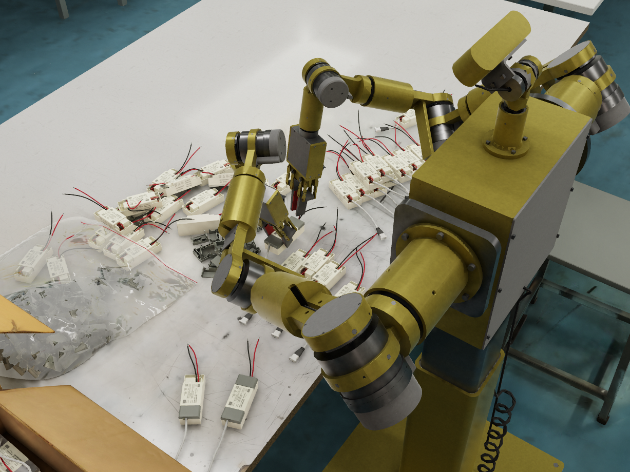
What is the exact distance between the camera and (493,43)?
1.020 meters

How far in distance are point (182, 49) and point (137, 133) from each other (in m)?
0.476

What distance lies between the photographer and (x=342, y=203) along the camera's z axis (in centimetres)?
188.9

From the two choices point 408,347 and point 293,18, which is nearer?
point 408,347

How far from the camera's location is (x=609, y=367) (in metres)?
2.465

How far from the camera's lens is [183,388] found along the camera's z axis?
4.759ft

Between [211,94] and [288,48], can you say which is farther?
[288,48]

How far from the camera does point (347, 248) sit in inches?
69.74

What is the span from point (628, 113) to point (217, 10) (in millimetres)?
1661

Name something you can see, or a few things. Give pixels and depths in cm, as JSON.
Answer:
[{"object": "white module", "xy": [193, 382], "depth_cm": 146.1}, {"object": "furniture", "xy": [598, 218], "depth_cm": 215.3}, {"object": "heaped driver", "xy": [132, 209], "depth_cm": 178.1}, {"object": "brown cardboard box", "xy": [3, 323], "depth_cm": 129.3}]

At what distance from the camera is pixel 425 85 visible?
2.287 meters

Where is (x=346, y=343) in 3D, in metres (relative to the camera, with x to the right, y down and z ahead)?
(0.039, 0.133, 0.909)

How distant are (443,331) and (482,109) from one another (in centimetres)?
42.5

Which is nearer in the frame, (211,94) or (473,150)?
(473,150)

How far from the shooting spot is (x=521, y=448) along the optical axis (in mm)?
1935

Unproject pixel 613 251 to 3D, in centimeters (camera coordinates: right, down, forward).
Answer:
(83.0, 4.2, 205.4)

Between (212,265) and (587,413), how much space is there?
135.5 centimetres

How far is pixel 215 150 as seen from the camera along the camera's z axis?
2054 mm
